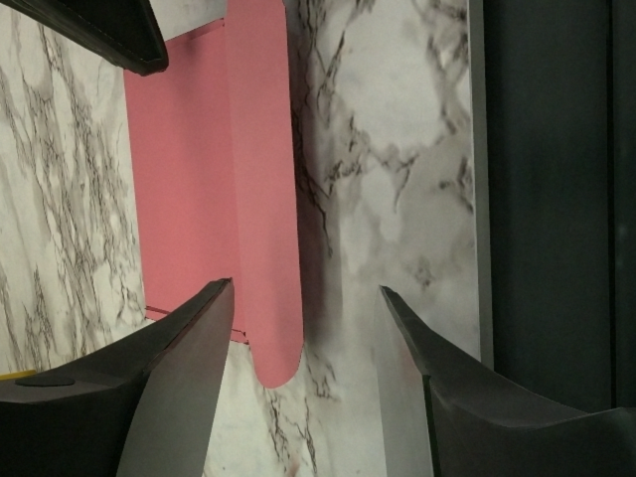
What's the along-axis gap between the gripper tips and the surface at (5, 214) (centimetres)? 19.8 centimetres more.
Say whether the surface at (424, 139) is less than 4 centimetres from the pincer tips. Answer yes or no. No
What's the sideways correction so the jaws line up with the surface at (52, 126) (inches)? Best guess: 7.9 inches left.
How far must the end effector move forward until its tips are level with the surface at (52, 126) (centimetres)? 19.4 centimetres along the approach axis.
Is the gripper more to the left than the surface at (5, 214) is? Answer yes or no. No
